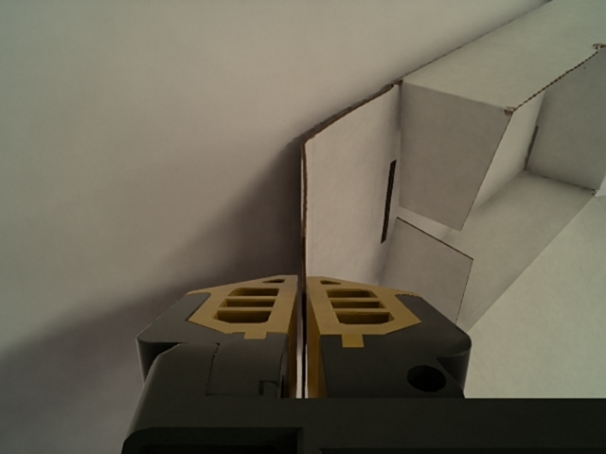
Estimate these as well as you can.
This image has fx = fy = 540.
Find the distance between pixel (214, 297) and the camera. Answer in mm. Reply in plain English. The distance from the camera to pixel (214, 297) is 121 millimetres.
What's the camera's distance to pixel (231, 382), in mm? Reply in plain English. Measured from the camera, pixel (231, 382) is 74 millimetres away.
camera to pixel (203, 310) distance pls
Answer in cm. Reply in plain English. Seen from the camera, pixel (203, 310) lies at a depth of 10.8 centimetres.
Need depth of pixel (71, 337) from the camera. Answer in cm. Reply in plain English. The z-distance from the camera to pixel (71, 337) is 12.6 centimetres.
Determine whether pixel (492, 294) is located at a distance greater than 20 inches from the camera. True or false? False
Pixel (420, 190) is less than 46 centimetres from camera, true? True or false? True
